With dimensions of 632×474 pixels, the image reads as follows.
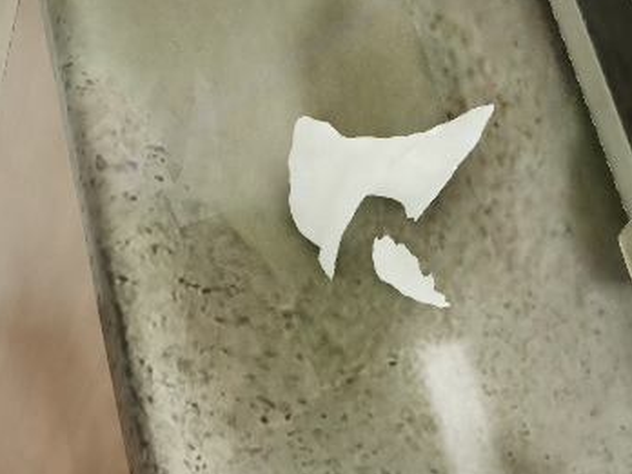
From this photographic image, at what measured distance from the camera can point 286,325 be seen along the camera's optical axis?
1.795 ft

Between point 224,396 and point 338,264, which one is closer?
point 224,396

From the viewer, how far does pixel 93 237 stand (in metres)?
0.55

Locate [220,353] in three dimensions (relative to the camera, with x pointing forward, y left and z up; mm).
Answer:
(531, 38, -46)

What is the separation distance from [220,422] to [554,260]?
0.18 metres

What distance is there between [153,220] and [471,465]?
6.45 inches

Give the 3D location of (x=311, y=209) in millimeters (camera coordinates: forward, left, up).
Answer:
(560, 2, 11)

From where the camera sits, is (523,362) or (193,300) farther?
(523,362)

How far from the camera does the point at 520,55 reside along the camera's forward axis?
0.67m

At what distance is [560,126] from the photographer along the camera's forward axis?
65.1 centimetres

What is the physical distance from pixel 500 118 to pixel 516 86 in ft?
0.08

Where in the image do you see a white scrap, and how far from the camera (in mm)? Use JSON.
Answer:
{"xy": [318, 151], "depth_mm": 542}

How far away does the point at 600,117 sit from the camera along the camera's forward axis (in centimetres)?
61.6

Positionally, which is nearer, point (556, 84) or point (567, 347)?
point (567, 347)

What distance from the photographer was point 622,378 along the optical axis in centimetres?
58.8

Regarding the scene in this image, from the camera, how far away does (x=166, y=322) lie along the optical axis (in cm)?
53.1

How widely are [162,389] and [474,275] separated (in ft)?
0.51

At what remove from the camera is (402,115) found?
0.62m
